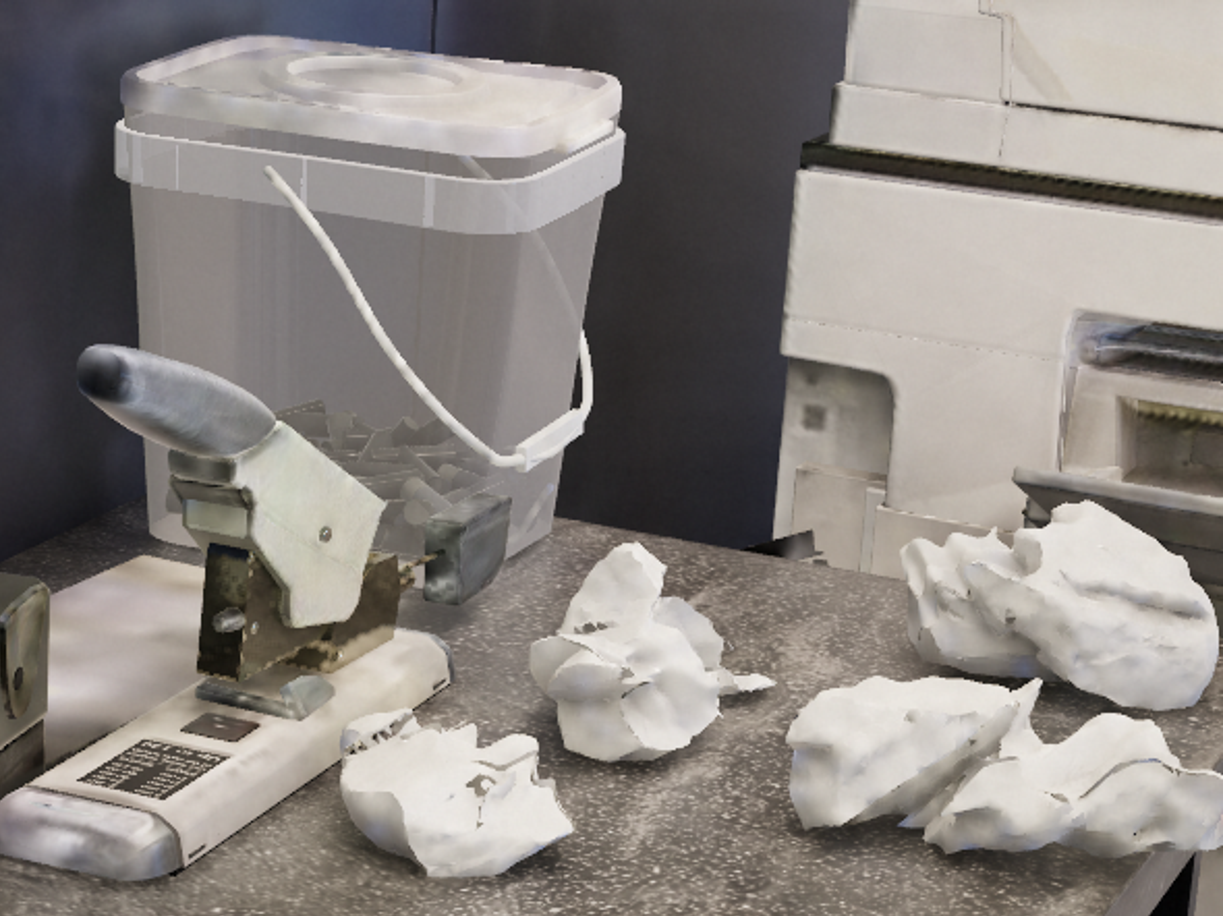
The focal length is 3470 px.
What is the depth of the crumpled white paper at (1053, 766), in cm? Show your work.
True size ≈ 17.9 cm
Edge pixels: (792, 760), (1214, 771)
Size in pixels = √((1214 − 792)² + (771 − 760)²) = 422 px
Distance from the camera = focal length × true size ÷ size in pixels = 3470 × 17.9 ÷ 422 = 147.2 cm
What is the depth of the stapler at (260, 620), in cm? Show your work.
True size ≈ 18.7 cm
Edge pixels: (217, 847), (296, 432)
Size in pixels = √((296 − 217)² + (847 − 432)²) = 422 px
Distance from the camera = focal length × true size ÷ size in pixels = 3470 × 18.7 ÷ 422 = 153.8 cm
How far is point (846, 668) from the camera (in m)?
1.72
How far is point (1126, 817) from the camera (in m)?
1.45
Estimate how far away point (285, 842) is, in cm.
146.3
